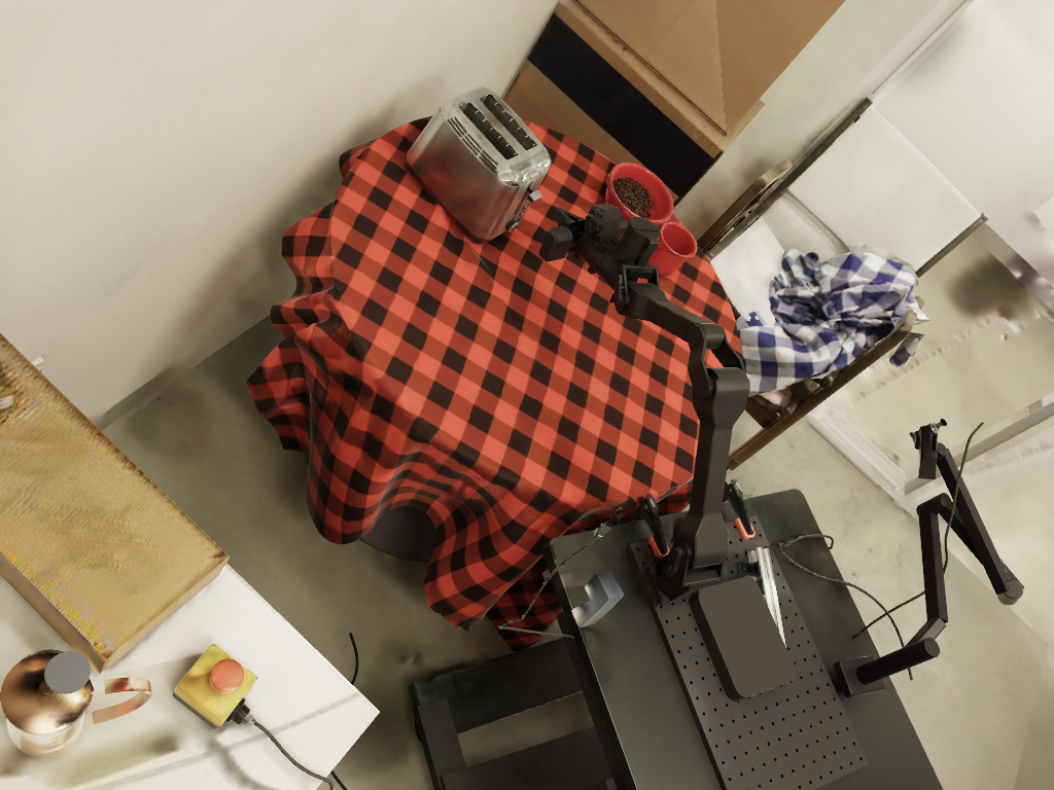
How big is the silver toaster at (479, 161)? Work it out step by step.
True span ≈ 25.6 cm
Edges: (435, 112), (525, 212)
Span in pixels = √((525 - 435)² + (212 - 112)²) = 135 px
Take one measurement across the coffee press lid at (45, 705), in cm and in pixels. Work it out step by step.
True span ≈ 8.6 cm
Edges: (45, 652), (45, 734)
Span in pixels = 734 - 652 = 82 px
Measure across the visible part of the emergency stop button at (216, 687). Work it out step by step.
True span ≈ 10.8 cm
Edges: (191, 668), (255, 717)
Span in pixels = √((255 - 191)² + (717 - 668)²) = 81 px
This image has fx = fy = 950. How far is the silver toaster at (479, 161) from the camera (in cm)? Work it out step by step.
Depth = focal length × true span / span in pixels = 950 × 25.6 / 135 = 180.1 cm
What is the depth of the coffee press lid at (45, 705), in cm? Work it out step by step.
Depth = focal length × true span / span in pixels = 950 × 8.6 / 82 = 99.6 cm
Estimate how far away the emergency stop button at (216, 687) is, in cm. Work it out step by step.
Depth = focal length × true span / span in pixels = 950 × 10.8 / 81 = 126.7 cm
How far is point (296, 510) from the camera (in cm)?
222.6
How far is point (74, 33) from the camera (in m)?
1.058
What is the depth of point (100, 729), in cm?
116.3
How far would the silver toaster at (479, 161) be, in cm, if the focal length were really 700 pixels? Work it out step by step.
Depth = focal length × true span / span in pixels = 700 × 25.6 / 135 = 132.7 cm
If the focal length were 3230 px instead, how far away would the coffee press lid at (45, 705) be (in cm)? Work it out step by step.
Depth = focal length × true span / span in pixels = 3230 × 8.6 / 82 = 338.8 cm
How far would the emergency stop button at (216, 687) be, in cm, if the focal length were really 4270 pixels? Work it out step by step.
Depth = focal length × true span / span in pixels = 4270 × 10.8 / 81 = 569.3 cm
